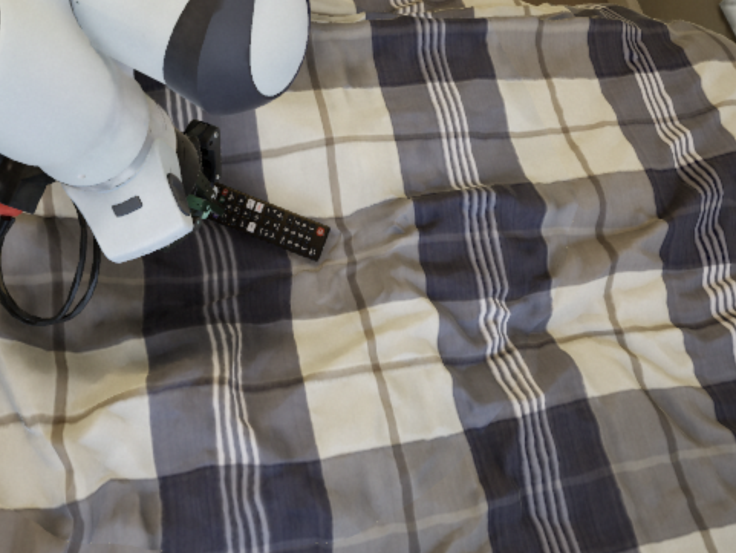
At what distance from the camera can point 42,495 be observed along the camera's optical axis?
1.682 feet

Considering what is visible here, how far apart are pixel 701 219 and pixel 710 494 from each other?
33.1 cm

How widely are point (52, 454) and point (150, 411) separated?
84 mm

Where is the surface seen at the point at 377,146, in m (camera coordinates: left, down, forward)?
(-0.011, -0.153, 0.712)

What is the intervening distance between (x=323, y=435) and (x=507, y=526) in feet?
0.686

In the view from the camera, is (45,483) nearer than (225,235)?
Yes

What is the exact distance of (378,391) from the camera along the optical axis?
0.614 meters

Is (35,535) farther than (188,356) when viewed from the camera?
No

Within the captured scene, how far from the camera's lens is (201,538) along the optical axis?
1.763 ft

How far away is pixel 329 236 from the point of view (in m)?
0.700

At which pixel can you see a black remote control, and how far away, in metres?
(279, 235), 0.674 metres

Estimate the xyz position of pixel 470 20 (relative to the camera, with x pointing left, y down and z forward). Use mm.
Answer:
(-135, -335, 793)

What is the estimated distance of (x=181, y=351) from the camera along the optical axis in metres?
0.591

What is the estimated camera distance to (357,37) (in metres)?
0.760

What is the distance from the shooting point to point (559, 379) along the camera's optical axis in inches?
25.82

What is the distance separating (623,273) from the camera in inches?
28.41

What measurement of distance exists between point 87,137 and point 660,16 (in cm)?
183.4

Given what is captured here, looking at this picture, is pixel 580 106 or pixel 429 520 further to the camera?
pixel 580 106
